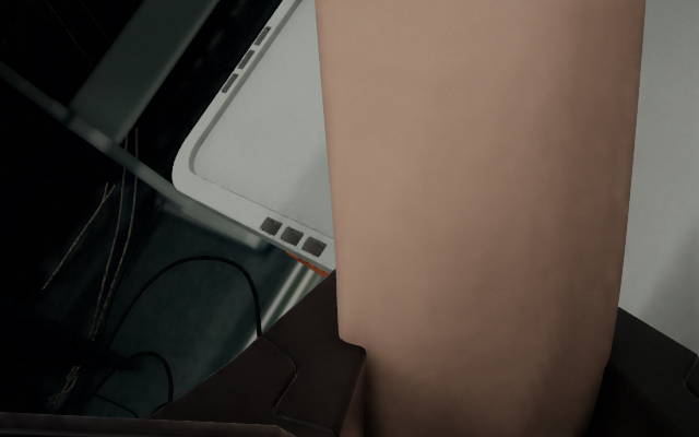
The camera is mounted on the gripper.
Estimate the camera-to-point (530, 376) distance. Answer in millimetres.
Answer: roughly 69 mm
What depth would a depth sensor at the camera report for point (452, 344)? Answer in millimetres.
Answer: roughly 70 mm
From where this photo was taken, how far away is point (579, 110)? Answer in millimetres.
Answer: roughly 61 mm
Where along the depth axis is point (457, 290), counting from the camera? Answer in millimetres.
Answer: roughly 69 mm
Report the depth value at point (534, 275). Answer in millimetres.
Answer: roughly 66 mm
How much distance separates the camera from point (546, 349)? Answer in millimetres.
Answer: roughly 68 mm
